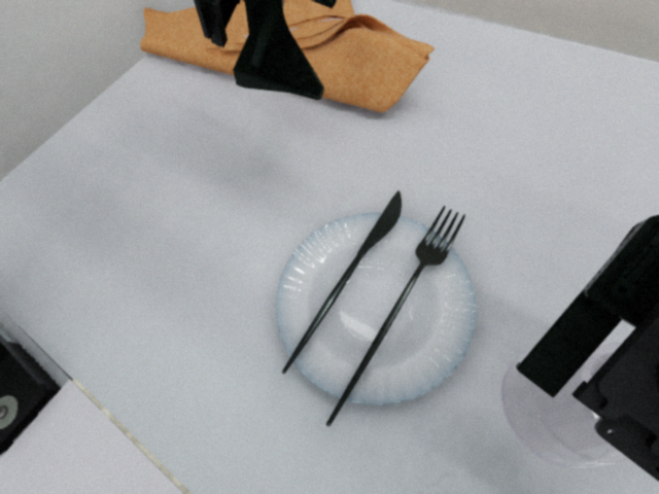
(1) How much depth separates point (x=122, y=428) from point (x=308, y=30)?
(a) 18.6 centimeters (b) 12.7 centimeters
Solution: (a) 18.6 centimeters
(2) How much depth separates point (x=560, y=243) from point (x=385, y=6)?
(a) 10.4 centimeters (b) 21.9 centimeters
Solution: (b) 21.9 centimeters
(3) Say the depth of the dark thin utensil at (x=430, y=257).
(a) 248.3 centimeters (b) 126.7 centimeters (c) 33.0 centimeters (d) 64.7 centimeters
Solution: (c) 33.0 centimeters
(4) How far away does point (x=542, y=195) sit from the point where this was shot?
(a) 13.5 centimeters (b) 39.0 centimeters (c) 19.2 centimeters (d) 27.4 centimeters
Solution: (b) 39.0 centimeters
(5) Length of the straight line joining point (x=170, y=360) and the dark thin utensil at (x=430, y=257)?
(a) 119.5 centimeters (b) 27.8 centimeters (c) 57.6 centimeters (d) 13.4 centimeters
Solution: (b) 27.8 centimeters
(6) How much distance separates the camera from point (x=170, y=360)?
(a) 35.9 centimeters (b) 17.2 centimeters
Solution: (a) 35.9 centimeters
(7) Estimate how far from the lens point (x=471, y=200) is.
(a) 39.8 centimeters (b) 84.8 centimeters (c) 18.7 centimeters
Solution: (a) 39.8 centimeters
